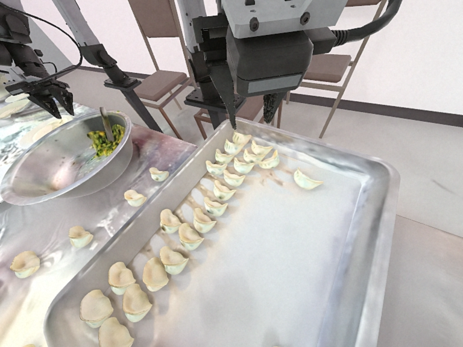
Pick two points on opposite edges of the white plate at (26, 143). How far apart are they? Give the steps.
Actual size ≈ 16.6 cm
Edge pixels: (20, 146), (52, 117)
Apparent size = sqrt((52 - 20)^2 + (146 - 117)^2) = 43 px
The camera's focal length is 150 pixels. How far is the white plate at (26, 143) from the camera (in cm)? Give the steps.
Depth = focal length * actual size / apparent size = 150 * 16.6 / 43 = 57.9 cm
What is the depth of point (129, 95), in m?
0.75
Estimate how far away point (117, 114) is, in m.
0.41
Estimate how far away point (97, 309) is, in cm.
21.9
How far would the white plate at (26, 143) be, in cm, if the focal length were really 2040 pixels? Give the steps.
Depth = focal length * actual size / apparent size = 2040 * 16.6 / 43 = 787.5 cm
